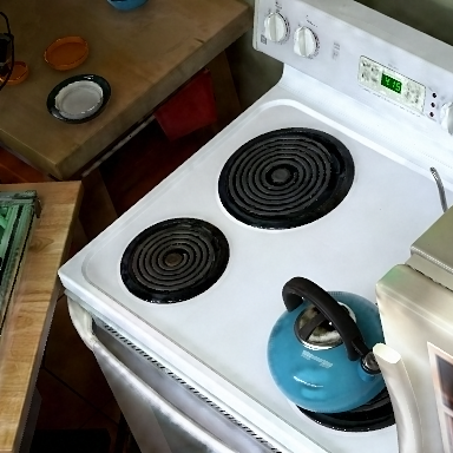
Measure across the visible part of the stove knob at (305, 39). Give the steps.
Real span ≈ 5.1 cm
Endpoints: (305, 27), (305, 56)
Span in pixels = 56 - 27 = 29 px
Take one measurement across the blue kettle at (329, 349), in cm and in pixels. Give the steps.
Real span ≈ 19.3 cm
Endpoints: (312, 411), (346, 291)
Span in pixels = √((346 - 312)² + (411 - 291)²) = 125 px
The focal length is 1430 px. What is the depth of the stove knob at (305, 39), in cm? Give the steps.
Depth = focal length × real span / span in pixels = 1430 × 5.1 / 29 = 251.5 cm
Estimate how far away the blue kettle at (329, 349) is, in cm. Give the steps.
Depth = focal length × real span / span in pixels = 1430 × 19.3 / 125 = 220.8 cm
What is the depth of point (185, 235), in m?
2.485
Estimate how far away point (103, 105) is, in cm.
274.5
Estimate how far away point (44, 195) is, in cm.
267.7
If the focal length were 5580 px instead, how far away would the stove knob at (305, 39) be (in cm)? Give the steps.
Depth = focal length × real span / span in pixels = 5580 × 5.1 / 29 = 981.3 cm
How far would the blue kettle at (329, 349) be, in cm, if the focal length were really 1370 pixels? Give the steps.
Depth = focal length × real span / span in pixels = 1370 × 19.3 / 125 = 211.5 cm
